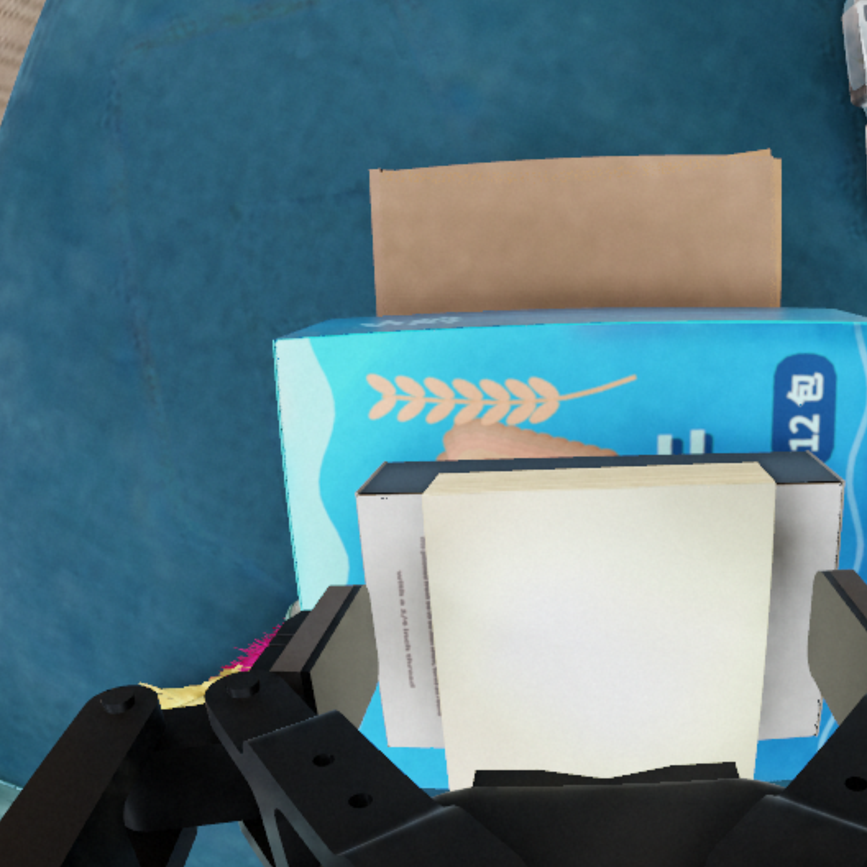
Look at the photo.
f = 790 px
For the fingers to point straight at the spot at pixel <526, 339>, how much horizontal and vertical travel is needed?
Left 1.6 centimetres, up 4.8 centimetres
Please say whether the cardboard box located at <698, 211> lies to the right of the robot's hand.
Yes
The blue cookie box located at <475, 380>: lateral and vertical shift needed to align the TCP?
Left 2.8 centimetres, up 3.8 centimetres
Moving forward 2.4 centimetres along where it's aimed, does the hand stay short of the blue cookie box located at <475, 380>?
Yes
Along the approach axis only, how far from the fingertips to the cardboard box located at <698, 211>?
About 10.5 centimetres
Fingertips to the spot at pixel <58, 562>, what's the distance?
About 43.6 centimetres
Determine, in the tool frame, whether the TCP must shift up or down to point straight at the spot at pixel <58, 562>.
Down
